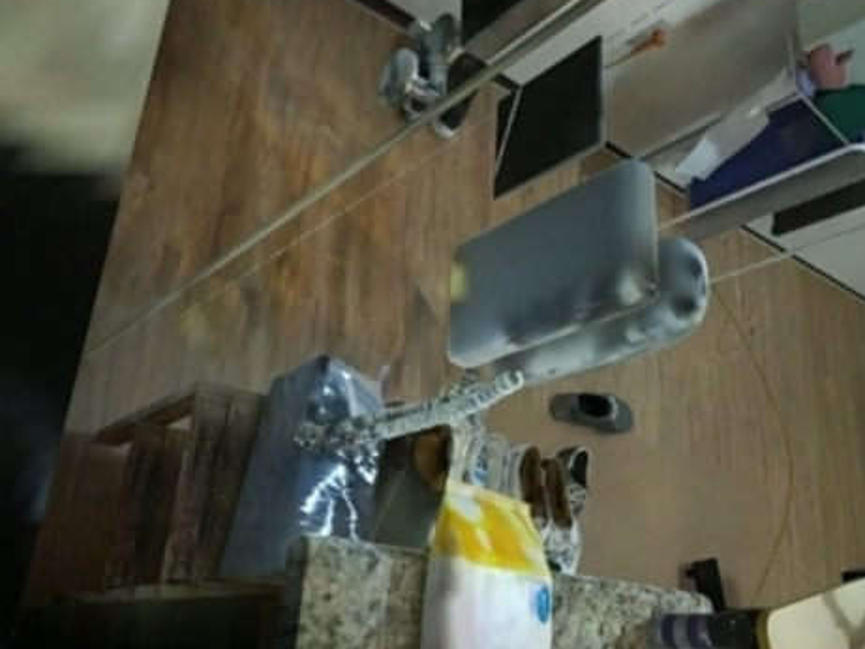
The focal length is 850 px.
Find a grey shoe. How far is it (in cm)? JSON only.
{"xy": [569, 413], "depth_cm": 219.6}
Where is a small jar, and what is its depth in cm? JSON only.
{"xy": [693, 633], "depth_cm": 97.0}
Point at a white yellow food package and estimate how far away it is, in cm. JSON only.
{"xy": [500, 603], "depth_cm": 80.8}
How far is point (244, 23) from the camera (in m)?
1.93
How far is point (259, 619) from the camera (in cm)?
75.1
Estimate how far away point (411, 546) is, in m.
1.19
